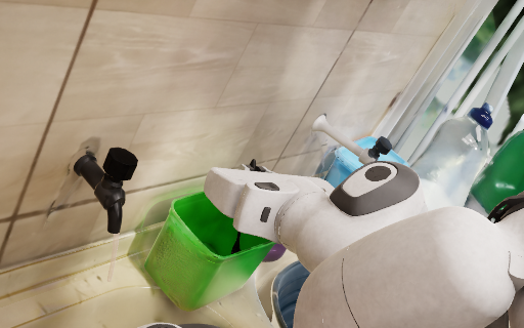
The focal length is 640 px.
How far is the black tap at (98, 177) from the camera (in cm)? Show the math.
Physical size ≈ 8.7 cm
Opposite edges: (86, 154), (121, 218)
Size in the image = √((121 − 86)² + (218 − 154)²) = 73 px
Distance from the camera = focal length × physical size ÷ size in the image = 640 × 8.7 ÷ 73 = 76.3 cm
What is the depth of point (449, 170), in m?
1.306
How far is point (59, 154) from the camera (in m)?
0.701
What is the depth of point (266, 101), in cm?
97.2
